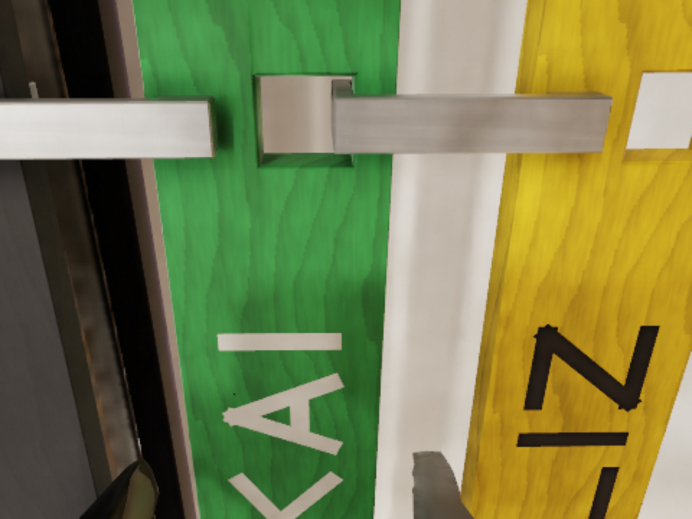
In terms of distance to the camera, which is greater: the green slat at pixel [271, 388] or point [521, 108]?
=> the green slat at pixel [271, 388]
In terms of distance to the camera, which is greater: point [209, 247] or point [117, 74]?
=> point [117, 74]
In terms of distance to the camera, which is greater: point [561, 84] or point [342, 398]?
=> point [342, 398]
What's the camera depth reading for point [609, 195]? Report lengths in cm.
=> about 9.4 cm
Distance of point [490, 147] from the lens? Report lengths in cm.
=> about 8.5 cm
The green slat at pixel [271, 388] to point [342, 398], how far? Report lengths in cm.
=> about 1.3 cm
